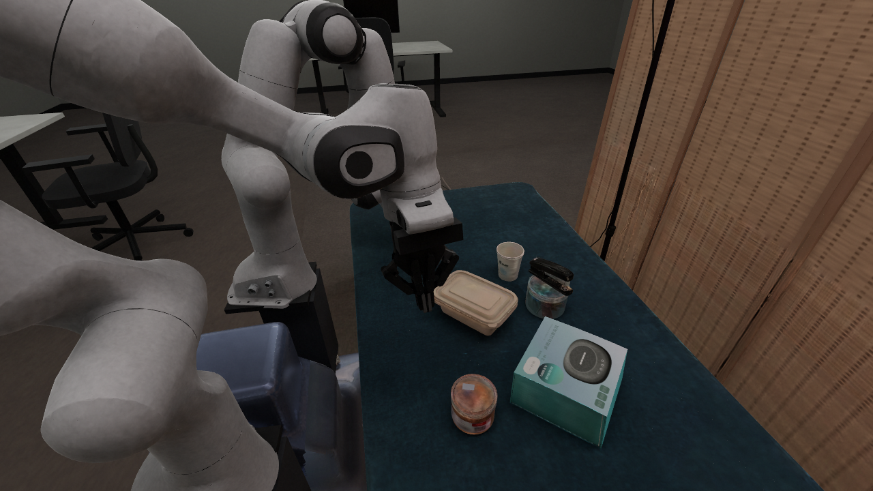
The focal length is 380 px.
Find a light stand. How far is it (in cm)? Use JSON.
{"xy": [659, 44], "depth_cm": 112.5}
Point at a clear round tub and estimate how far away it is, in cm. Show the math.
Pixel: (550, 309)
Endpoints: (525, 301), (564, 310)
Size in the image = √((564 − 525)² + (310 − 301)²) = 40 px
Actual size ≈ 9.5 cm
Depth = focal length × actual size / size in the image = 380 × 9.5 / 40 = 90.2 cm
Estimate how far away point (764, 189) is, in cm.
117.9
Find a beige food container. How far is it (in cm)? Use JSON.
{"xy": [448, 310], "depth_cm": 92.2}
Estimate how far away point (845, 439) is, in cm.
100.4
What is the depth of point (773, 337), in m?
1.199
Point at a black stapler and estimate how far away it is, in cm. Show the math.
Pixel: (554, 270)
Endpoints: (531, 260), (569, 284)
Size in the image = √((569 − 531)² + (284 − 260)²) = 45 px
Actual size ≈ 10.8 cm
Depth = focal length × actual size / size in the image = 380 × 10.8 / 45 = 91.2 cm
